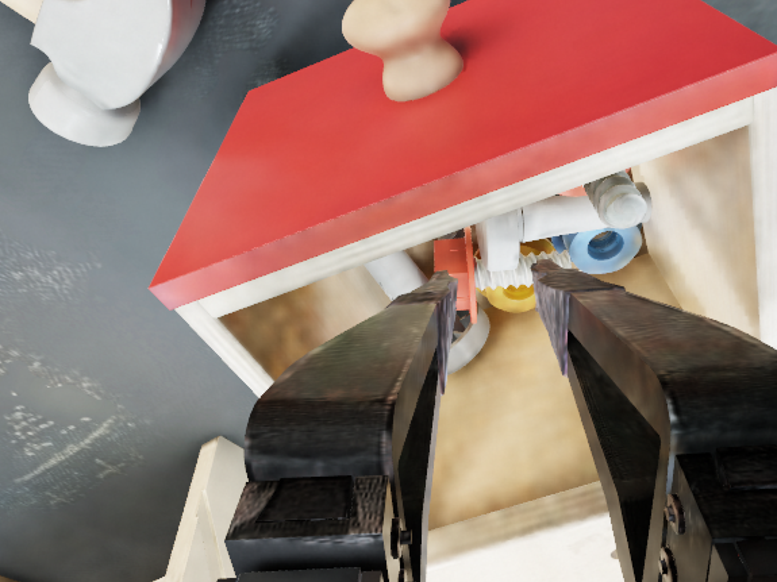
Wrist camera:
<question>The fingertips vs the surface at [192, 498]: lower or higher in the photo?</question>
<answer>higher</answer>
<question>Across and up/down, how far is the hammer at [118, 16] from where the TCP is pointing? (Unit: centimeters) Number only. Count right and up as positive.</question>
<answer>[-9.4, 6.5]</answer>
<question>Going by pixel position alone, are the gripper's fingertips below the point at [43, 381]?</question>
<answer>no</answer>
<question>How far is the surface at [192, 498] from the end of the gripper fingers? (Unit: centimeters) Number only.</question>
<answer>20.1</answer>
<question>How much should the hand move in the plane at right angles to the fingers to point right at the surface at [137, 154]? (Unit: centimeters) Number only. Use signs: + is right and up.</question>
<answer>[-11.9, 1.5]</answer>
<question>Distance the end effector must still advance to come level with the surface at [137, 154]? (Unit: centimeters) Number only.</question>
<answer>5.1</answer>
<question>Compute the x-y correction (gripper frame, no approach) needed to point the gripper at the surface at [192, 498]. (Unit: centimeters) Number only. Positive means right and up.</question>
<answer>[-13.1, -14.9]</answer>
